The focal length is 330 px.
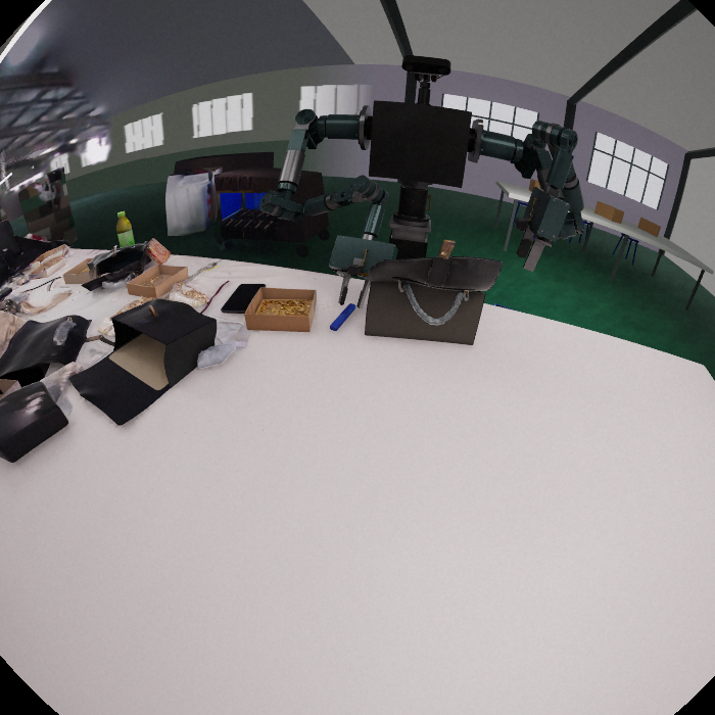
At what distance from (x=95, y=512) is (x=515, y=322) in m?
0.990

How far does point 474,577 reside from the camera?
32.4 centimetres

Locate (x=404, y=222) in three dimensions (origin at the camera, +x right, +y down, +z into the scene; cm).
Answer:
(16.3, -47.0, 106.5)

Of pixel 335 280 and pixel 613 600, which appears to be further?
pixel 335 280

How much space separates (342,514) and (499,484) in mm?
234

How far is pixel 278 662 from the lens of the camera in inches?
9.38

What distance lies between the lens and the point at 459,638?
0.263 m

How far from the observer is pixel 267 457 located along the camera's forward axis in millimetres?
462

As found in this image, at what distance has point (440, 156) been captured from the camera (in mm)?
890

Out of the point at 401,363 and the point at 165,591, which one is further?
the point at 401,363

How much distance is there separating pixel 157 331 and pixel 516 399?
70.3 centimetres

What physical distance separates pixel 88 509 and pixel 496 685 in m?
0.588

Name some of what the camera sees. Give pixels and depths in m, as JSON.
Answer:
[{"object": "dark handbag", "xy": [400, 296], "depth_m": 0.649}]

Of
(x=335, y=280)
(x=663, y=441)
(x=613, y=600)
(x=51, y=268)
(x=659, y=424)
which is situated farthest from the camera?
(x=51, y=268)

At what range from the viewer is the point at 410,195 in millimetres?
1017

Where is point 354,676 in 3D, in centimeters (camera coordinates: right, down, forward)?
(-0.6, 33.9, 23.1)

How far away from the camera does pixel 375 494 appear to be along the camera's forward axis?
423 mm

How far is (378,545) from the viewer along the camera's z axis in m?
0.363
